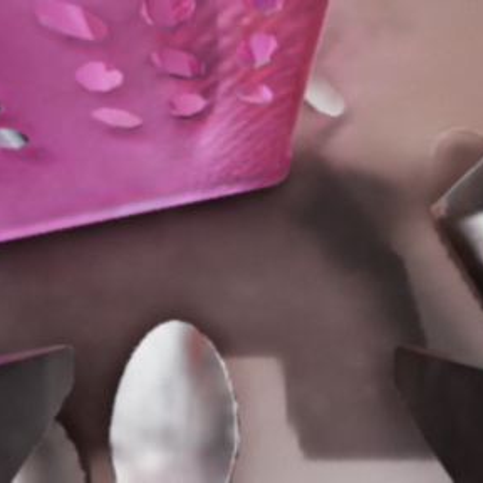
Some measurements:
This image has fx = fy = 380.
Q1. Please give the horizontal and the vertical move that line up the jaws with the steel spoon near (170, 396). Give it in m. Number only. Positive means right and down.
A1. -0.020, 0.015

Q2. How far forward along the tool axis does the steel spoon near (170, 396) sit relative to the gripper's fingertips? Give it in m. Number only.
A2. 0.014

Q3. sideways + vertical offset from gripper axis to the spot at pixel (153, 0)
Give it in m. Number only. Count right and down as positive.
A3. -0.022, -0.101

Q4. From the wrist camera, does the spot at pixel (176, 405) show up left or right of the gripper?
A4. left

Q5. In the approach direction, what's the distance between the fingertips and the spot at pixel (176, 405)? Give it in m. Number only.
A5. 0.014

Q6. Say the depth of the spot at pixel (153, 0). Give it in m. Number only.
A6. 0.105

